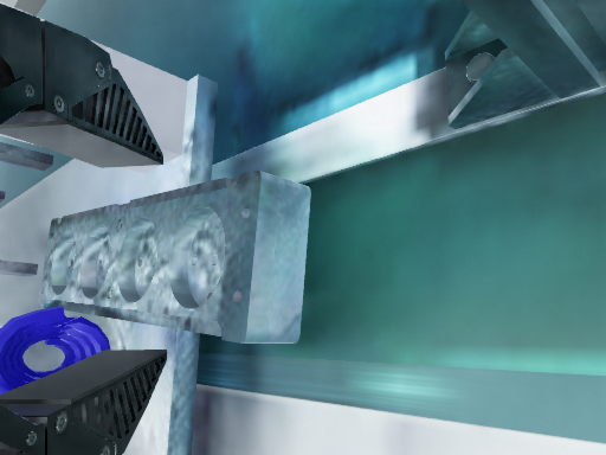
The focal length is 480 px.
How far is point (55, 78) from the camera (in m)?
0.129
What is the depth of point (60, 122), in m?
0.135
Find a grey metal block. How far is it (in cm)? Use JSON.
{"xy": [236, 238], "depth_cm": 15.5}
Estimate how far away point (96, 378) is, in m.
0.154
